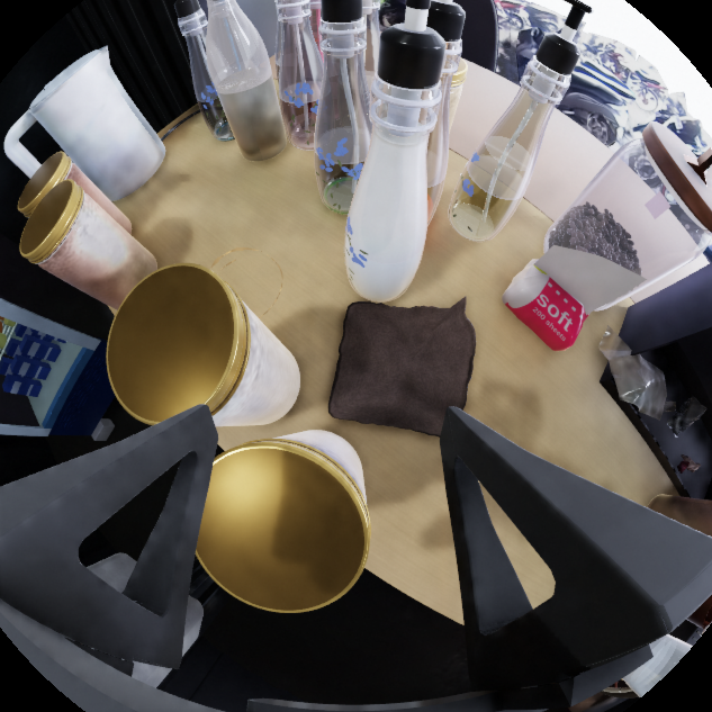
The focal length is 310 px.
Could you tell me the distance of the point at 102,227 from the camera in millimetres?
216

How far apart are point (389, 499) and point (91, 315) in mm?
1458

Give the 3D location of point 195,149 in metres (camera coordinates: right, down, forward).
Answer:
(-0.267, -0.344, 0.381)

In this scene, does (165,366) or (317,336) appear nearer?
(165,366)

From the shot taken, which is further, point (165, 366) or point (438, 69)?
point (165, 366)

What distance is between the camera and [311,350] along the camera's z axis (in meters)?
0.311

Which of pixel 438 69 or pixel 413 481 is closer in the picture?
pixel 438 69

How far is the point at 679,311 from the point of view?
202mm

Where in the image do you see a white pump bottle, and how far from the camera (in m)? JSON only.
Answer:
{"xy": [390, 186], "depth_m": 0.163}

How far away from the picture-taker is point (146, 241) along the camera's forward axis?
34.3 centimetres

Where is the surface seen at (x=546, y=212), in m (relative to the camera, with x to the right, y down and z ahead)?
(0.276, -0.208, 0.353)

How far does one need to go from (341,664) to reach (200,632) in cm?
122.0

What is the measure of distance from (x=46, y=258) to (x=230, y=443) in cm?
26.8

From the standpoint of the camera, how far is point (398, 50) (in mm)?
80

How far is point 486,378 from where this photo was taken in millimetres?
305

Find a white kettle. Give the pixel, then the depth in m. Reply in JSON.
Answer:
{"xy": [116, 153], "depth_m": 0.285}

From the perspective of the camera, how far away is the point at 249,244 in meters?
0.337

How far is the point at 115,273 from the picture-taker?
10.04 inches

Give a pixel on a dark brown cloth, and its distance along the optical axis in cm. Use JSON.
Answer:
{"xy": [425, 366], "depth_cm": 30.3}

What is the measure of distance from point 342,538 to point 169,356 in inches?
4.65
